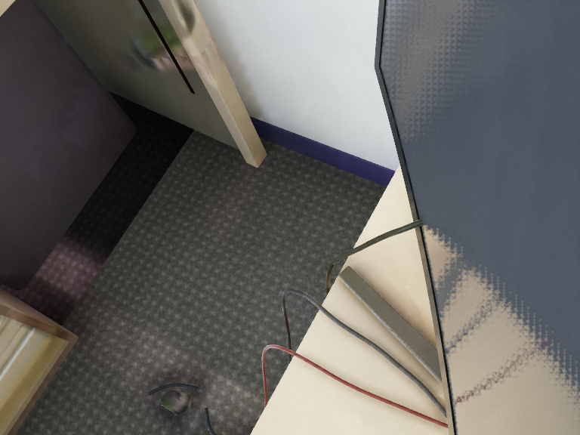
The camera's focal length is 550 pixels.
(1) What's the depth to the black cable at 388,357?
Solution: roughly 0.55 metres
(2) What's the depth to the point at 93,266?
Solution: roughly 1.58 metres
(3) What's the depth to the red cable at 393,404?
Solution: roughly 0.53 metres
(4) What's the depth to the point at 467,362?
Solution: roughly 0.34 metres
